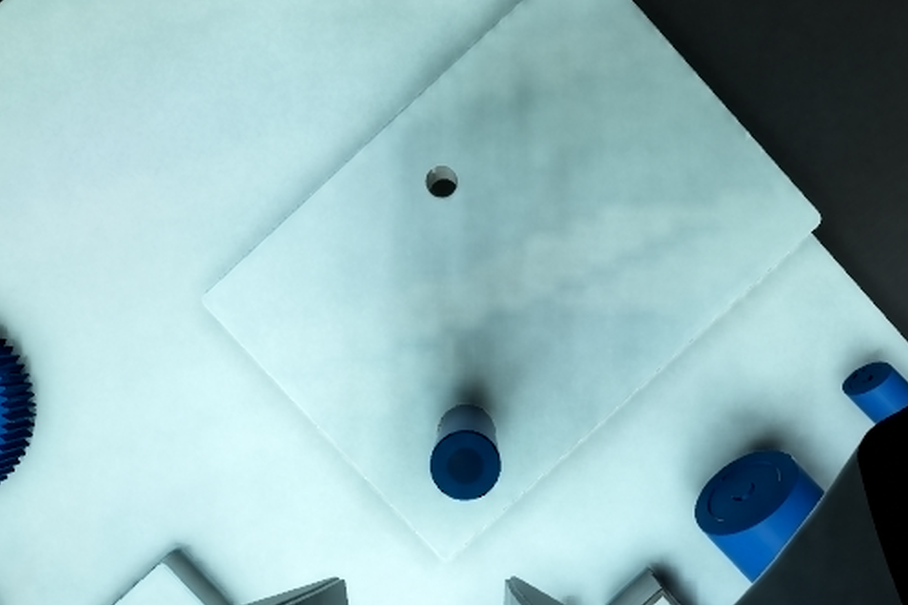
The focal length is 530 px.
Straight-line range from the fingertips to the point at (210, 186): 136 millimeters.
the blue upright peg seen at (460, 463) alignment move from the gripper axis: Right by 7 millimeters, up by 20 millimeters.
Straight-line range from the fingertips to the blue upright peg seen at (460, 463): 28 millimeters.
